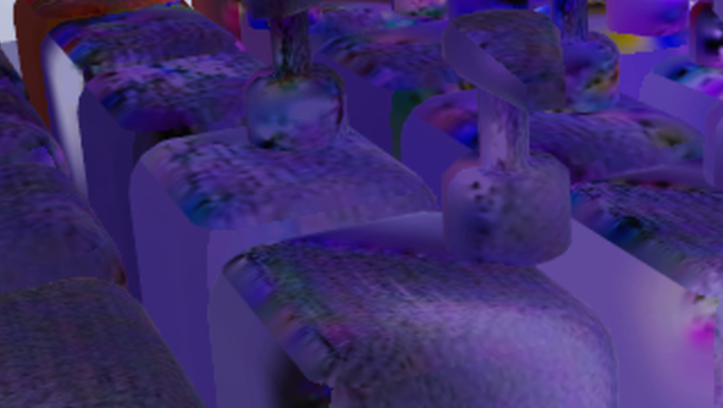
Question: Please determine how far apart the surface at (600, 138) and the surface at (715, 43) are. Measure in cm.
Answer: Somewhere around 7.0 cm.

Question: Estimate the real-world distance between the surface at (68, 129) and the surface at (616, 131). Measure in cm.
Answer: Estimated: 20.6 cm.

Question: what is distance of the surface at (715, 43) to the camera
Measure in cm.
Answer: 39.2 cm, roughly.

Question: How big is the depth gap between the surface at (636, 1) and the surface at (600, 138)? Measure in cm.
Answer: That's about 8.9 cm.

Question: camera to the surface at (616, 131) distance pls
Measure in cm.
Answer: That's 34.6 cm.

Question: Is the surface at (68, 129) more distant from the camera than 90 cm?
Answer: No.

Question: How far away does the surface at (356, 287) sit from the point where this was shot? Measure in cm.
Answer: It's 26.7 cm away.

